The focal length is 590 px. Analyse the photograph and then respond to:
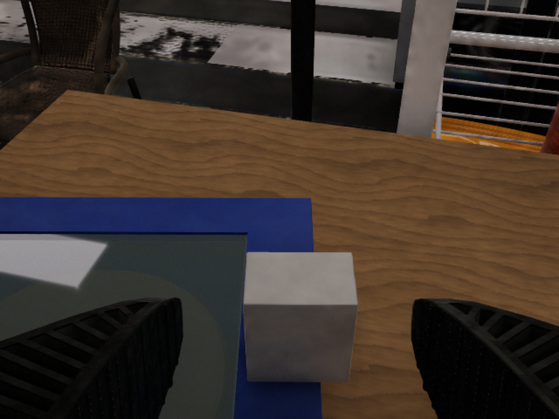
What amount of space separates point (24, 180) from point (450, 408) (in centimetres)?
18.0

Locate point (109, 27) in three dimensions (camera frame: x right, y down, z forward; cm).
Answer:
(-34.6, -37.1, 120.8)

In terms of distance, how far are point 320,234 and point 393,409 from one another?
65 millimetres

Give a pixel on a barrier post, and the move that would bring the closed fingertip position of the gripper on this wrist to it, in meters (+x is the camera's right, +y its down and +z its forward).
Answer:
(304, 61), offset (0.060, -0.398, 1.430)

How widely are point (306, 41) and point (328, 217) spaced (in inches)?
53.78

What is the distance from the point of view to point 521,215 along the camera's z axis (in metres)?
0.198

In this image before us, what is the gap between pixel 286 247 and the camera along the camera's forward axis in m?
0.132

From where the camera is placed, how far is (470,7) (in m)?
1.806

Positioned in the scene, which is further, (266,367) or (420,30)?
(420,30)

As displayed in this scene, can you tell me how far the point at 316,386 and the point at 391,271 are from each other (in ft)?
0.261

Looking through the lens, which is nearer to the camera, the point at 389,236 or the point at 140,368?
the point at 140,368

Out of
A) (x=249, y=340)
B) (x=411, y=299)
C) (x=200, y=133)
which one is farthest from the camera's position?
(x=200, y=133)

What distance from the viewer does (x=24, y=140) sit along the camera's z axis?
23.4cm

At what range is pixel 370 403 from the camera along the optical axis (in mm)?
144

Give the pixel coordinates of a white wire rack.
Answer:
(426, 28)

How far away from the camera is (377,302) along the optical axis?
0.554 feet

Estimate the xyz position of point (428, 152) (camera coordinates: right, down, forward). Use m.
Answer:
(0.057, -0.022, 0.227)

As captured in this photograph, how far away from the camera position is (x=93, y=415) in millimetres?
66

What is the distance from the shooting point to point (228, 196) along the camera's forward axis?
0.677ft
